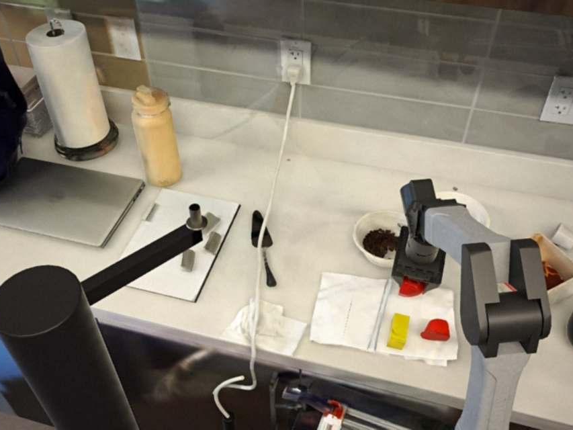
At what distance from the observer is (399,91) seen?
4.456 ft

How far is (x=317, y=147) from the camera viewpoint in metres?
1.51

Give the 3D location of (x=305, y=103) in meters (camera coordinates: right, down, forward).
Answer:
(0.046, -0.275, 1.451)

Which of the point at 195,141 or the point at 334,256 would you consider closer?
the point at 334,256

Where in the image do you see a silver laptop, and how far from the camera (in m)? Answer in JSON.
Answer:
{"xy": [105, 199], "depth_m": 1.403}

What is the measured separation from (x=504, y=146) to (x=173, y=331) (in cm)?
85.9

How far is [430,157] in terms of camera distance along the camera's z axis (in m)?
1.44

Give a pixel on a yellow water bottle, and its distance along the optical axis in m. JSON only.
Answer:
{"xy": [164, 168], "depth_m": 1.417}

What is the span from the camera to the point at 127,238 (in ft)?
4.38

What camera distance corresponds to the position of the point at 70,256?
4.263ft

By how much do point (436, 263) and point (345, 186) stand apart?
0.42 metres

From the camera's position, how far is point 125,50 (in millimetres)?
1480

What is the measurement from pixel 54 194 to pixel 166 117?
34.5cm

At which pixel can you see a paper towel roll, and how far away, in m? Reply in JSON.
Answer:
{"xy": [52, 66], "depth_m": 1.334}

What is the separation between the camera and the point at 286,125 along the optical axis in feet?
4.54

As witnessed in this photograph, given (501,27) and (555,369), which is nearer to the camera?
(555,369)

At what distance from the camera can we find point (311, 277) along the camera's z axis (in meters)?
1.26

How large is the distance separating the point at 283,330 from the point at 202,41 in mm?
715

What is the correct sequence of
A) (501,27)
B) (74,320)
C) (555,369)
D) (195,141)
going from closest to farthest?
1. (74,320)
2. (555,369)
3. (501,27)
4. (195,141)

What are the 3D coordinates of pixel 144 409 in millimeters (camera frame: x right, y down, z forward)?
(-366, 503, 1519)

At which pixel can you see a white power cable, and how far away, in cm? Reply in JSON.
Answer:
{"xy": [285, 134], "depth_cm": 137.8}
